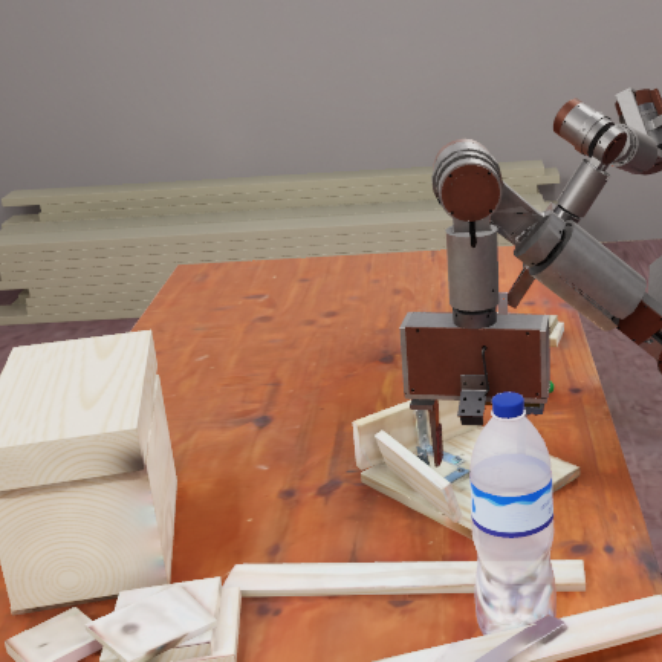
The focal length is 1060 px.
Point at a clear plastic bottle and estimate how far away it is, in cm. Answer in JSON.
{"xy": [499, 523], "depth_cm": 100.4}
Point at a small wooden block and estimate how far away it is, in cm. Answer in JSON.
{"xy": [168, 621], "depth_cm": 108.3}
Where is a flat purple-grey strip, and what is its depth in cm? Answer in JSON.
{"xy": [538, 627], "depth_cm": 103.2}
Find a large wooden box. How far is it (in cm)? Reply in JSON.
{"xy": [94, 531], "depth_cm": 114.6}
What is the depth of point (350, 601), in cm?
116.0
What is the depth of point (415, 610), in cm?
113.8
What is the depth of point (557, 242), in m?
1.095
